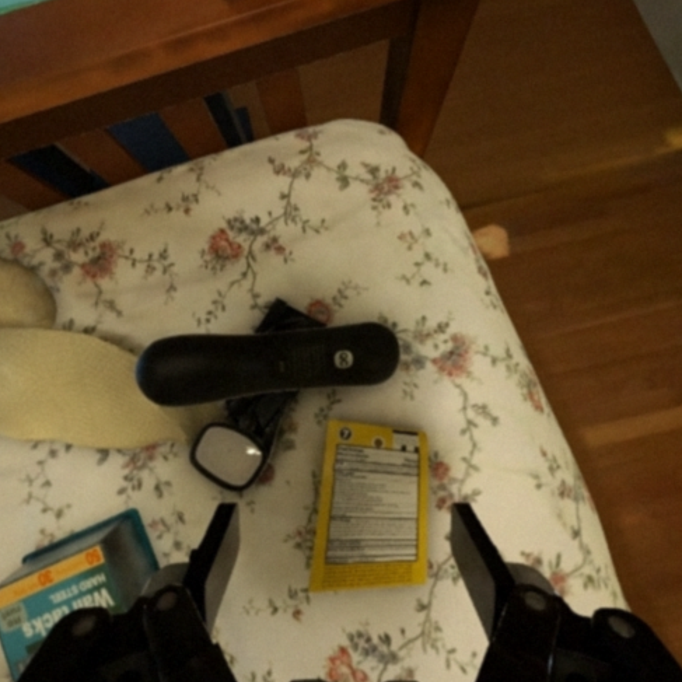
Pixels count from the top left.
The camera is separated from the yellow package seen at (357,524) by ten inches.
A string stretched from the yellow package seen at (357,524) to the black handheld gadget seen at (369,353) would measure five inches.
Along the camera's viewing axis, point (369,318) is twelve inches out.
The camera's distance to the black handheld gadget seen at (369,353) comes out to ten inches.
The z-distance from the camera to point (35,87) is eight inches.
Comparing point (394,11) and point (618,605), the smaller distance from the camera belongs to point (394,11).
